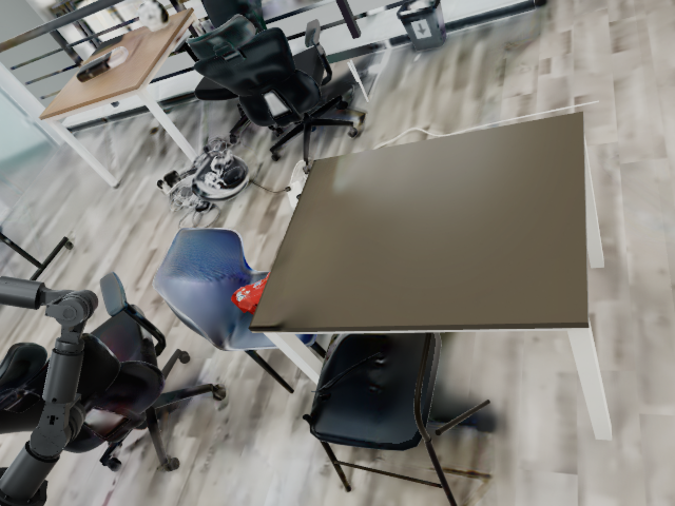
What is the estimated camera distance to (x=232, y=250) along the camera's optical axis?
2380 millimetres

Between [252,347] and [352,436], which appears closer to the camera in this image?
[352,436]

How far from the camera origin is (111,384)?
83.52 inches

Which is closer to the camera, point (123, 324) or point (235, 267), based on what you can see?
point (235, 267)

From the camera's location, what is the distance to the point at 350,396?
187.5 cm

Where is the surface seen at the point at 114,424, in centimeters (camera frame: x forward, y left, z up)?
(220.3, 88.3, -67.9)

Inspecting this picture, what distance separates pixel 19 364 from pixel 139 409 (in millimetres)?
684

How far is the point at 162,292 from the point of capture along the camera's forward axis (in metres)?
2.067

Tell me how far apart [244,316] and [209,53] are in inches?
55.33

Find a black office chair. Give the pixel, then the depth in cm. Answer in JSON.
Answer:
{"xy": [133, 370], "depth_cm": 219.1}

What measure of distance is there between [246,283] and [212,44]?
4.083 feet

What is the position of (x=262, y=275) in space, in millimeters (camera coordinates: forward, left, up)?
(2441, 332, -101)

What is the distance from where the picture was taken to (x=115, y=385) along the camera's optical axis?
2141 millimetres

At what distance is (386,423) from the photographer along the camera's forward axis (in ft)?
5.753

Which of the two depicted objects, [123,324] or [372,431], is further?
[123,324]

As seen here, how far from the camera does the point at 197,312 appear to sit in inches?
86.35

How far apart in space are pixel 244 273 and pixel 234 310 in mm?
182

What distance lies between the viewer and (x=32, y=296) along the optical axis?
1.381 meters
